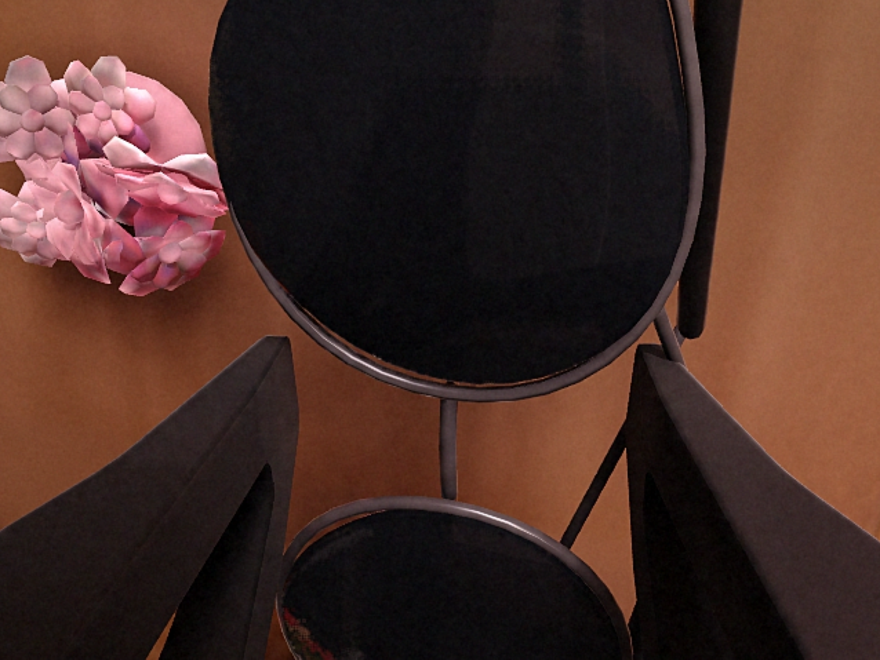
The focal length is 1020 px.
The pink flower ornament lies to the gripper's left.
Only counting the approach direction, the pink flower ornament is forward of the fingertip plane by 5.4 cm.
